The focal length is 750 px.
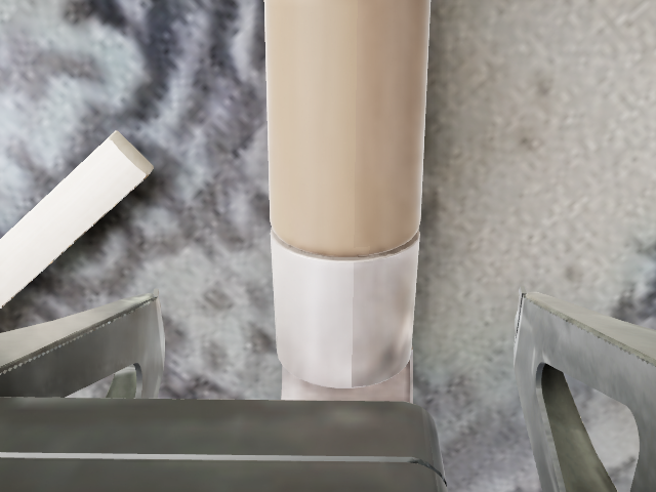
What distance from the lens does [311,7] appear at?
0.424 feet

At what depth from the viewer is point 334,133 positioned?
0.14m

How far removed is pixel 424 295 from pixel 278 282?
4.6cm

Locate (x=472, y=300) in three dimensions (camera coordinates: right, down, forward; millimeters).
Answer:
(36, 14, 189)

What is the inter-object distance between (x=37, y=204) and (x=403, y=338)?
0.09 meters

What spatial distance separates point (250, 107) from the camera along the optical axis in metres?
0.17

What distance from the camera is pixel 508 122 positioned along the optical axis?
0.17 meters

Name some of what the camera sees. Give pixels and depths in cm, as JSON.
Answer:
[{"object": "pale wooden strip", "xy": [53, 223], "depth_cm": 17.4}]

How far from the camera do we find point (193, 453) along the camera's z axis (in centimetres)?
6.8

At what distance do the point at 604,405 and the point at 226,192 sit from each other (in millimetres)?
116

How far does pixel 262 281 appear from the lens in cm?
18.7

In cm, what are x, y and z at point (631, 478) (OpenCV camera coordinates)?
(8.6, 6.6, 21.2)

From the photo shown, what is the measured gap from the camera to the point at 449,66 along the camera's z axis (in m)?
0.17

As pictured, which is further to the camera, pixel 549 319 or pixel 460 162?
pixel 460 162

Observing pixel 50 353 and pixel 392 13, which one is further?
pixel 392 13

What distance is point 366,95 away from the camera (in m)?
0.13

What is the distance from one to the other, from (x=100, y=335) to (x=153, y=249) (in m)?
0.07

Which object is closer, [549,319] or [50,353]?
[50,353]
